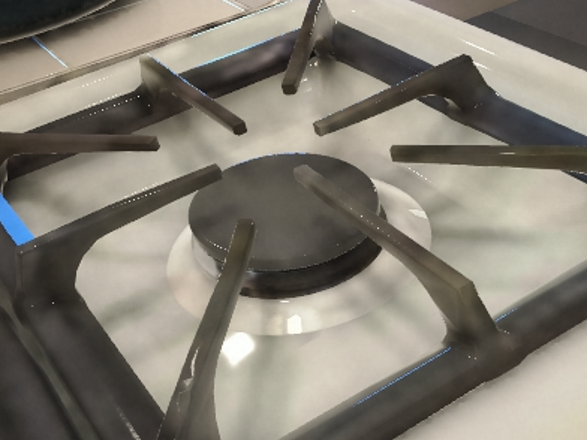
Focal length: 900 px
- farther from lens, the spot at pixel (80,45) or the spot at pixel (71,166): spot at pixel (80,45)
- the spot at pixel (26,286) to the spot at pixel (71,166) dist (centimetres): 12.7
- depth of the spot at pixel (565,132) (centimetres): 37.2
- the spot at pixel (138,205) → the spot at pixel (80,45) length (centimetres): 21.8
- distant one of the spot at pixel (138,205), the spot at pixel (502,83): spot at pixel (502,83)
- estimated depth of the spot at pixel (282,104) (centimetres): 48.1
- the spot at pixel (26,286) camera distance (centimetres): 32.2
